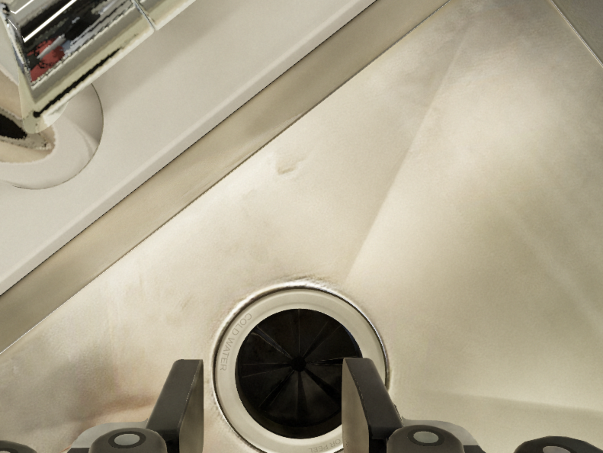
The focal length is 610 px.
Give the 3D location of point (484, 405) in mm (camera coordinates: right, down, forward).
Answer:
(122, 119, 416)

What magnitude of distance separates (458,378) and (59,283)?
262mm

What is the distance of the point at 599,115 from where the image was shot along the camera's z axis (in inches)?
16.22

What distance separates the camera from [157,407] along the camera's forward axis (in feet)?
0.369

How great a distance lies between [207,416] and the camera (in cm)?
41.1

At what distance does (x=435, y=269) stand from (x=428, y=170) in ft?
0.217

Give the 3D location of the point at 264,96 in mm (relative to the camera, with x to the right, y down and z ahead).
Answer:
(-17, -58, 273)

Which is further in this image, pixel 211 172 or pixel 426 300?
pixel 426 300

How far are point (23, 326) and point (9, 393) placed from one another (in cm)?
6.1

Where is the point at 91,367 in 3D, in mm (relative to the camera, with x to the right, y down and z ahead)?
(-140, 94, 403)

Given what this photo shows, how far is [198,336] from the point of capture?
1.347 ft

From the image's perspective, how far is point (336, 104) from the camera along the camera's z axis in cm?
40.6

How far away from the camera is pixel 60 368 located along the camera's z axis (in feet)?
1.317

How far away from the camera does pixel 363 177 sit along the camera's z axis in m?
0.412

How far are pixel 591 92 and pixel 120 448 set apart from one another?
0.404 metres

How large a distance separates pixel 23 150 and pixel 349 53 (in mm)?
193

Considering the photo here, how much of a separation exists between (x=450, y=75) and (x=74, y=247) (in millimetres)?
268

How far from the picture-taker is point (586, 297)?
0.415m

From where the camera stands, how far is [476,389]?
416mm

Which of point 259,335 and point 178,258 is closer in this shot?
point 178,258

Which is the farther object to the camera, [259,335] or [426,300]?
[259,335]
